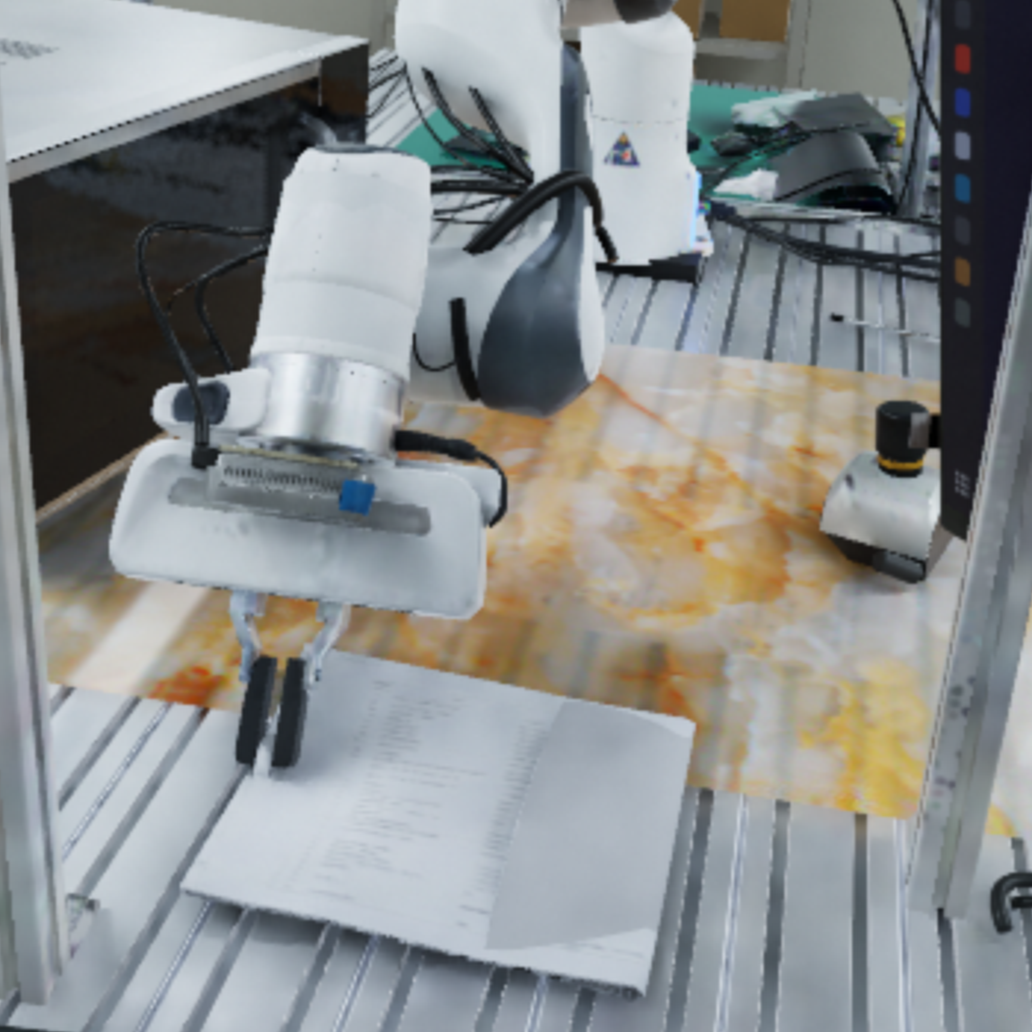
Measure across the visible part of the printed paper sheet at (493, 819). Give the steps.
Physical size ≈ 21.7 cm
Endpoints: (256, 763), (669, 862)
Apparent size = √((669 − 256)² + (862 − 763)²) = 425 px
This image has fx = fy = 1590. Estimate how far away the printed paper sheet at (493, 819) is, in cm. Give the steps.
Depth = focal length × physical size / apparent size = 1590 × 21.7 / 425 = 81.2 cm
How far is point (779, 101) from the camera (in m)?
2.402
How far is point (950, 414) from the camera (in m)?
0.786
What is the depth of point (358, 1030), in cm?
68.1
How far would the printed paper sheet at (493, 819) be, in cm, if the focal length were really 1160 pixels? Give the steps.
Depth = focal length × physical size / apparent size = 1160 × 21.7 / 425 = 59.2 cm
